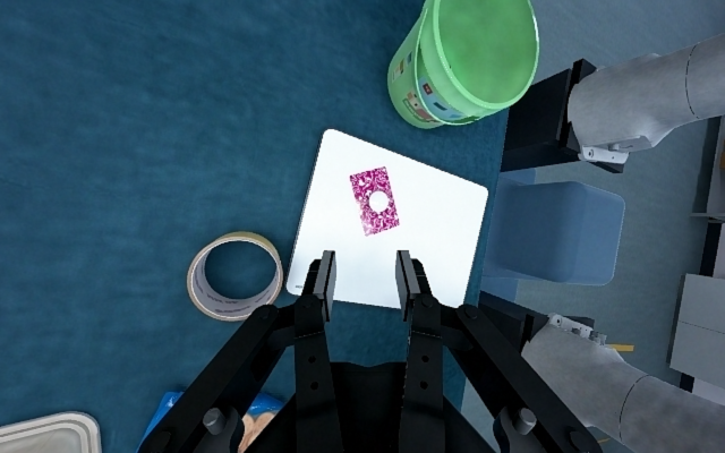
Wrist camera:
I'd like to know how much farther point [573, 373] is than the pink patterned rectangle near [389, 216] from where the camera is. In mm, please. 58 mm.
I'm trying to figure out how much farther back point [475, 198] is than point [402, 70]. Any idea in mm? 110 mm.
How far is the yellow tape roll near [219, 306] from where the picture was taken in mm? 262 mm.
